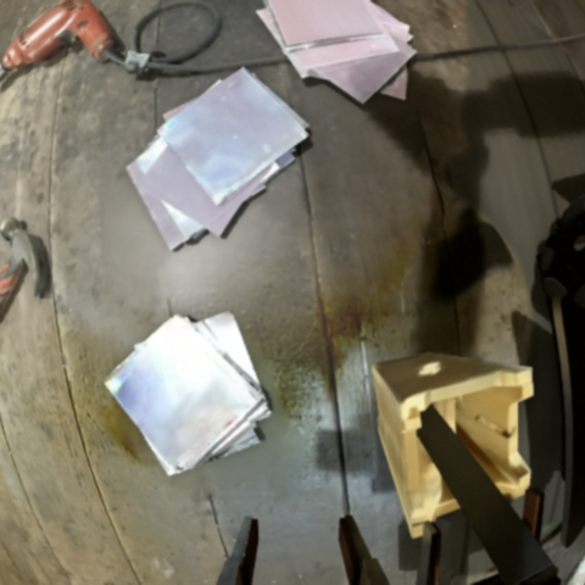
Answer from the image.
whats the distance to the light tan box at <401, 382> from the gripper fingers
Measured at the fingertips, my distance to the light tan box is 123 mm.
how far is the spot at <156, 384> in front of gripper along the direction its pointing
For the fingertips to be even with the spot at <156, 384>, the arm must advance 169 mm.
What's the sideways correction so the jaws line up with the spot at <156, 384>?
In the left-right direction, the spot at <156, 384> is displaced from the claw by 142 mm left.
I want to know the distance between the gripper fingertips and the spot at <173, 453>.
The spot at <173, 453> is located 222 mm from the end effector's fingertips.
